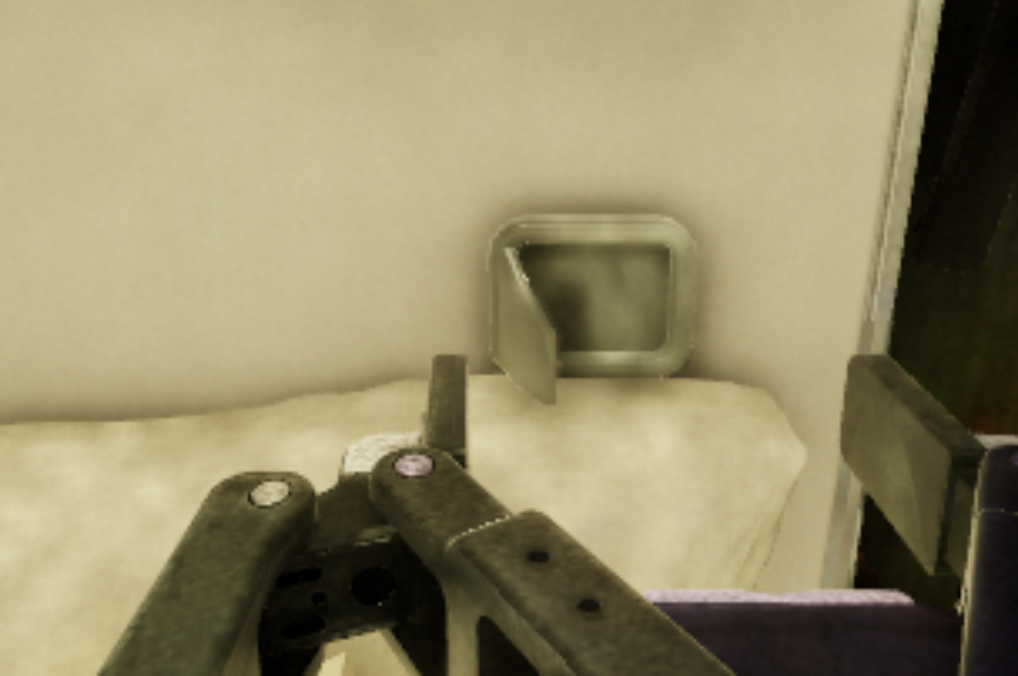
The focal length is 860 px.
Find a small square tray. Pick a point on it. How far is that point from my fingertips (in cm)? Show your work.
Where the fingertips would meet: pixel (652, 385), depth ≈ 17.1 cm
Small square tray: pixel (604, 292), depth ≈ 22.1 cm
Ahead = object depth - fingertip depth = 22.1 - 17.1 = 5.0 cm
Right of the fingertips ≈ -0.3 cm
Down from the fingertips ≈ -1.5 cm
Total distance = √(ahead² + right² + down²) = √(5.0² + (-0.3)² + (-1.5)²) = 5.2 cm
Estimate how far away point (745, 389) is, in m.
0.224
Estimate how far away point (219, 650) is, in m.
0.085
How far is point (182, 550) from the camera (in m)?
0.099
